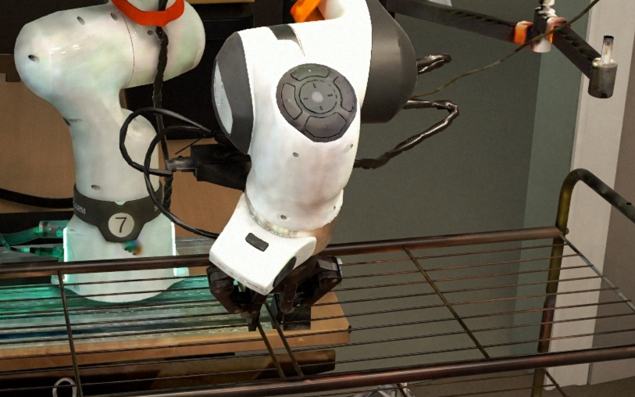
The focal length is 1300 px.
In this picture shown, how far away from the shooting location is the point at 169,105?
238.0 cm

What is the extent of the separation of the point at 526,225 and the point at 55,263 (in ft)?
6.522

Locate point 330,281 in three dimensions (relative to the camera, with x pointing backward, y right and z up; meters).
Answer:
(-1.279, 0.013, -0.082)

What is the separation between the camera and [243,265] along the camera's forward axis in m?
1.135

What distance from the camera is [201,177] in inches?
48.26

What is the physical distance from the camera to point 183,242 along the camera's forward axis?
195.1 centimetres

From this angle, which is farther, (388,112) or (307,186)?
(388,112)

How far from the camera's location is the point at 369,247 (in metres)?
1.494

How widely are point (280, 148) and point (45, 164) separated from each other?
131.3 centimetres

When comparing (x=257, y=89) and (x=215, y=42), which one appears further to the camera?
(x=215, y=42)

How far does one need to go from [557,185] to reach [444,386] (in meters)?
0.587

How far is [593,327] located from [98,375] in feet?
5.729

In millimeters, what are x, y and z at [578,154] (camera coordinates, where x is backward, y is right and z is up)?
(-2971, 597, 101)

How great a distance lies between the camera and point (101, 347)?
67.89 inches

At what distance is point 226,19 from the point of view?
2314 millimetres

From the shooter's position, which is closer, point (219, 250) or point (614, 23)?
point (219, 250)

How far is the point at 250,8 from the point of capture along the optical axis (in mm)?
2376
